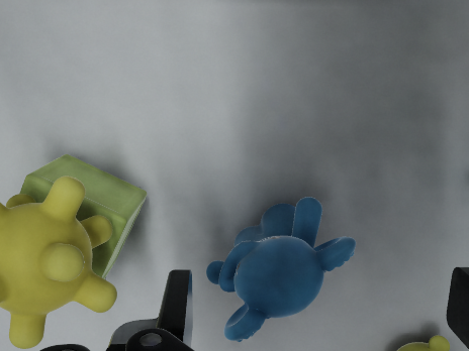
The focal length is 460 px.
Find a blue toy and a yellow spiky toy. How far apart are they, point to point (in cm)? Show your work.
Blue toy: pixel (292, 280), depth ≈ 20.3 cm
Yellow spiky toy: pixel (26, 260), depth ≈ 18.1 cm
Difference in the image plane ≈ 10.9 cm
Depth difference = 20.3 - 18.1 = 2.2 cm
Straight-line distance = √(difference in the image plane² + depth difference²) = √(10.9² + 2.2²) = 11.1 cm
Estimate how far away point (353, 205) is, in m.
0.279
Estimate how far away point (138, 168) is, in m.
0.280
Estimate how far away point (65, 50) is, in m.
0.262
